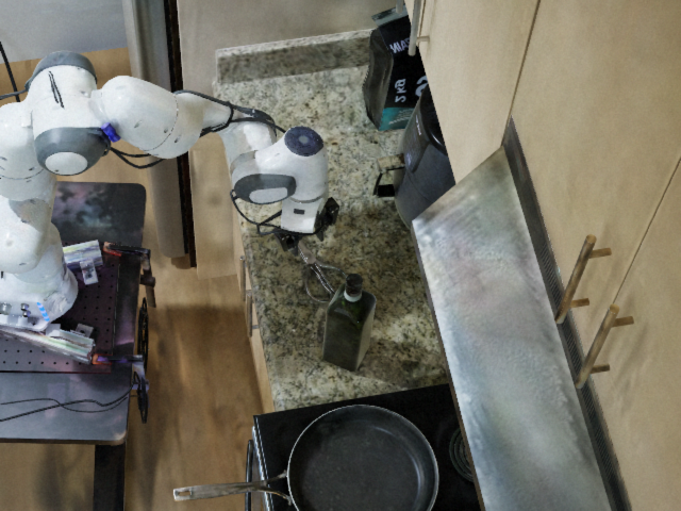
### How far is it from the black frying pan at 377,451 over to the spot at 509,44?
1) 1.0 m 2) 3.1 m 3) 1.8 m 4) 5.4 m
1

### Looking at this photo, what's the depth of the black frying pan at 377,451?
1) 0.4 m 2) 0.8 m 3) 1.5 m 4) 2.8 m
4

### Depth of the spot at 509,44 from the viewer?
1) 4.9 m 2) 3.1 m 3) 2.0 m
3

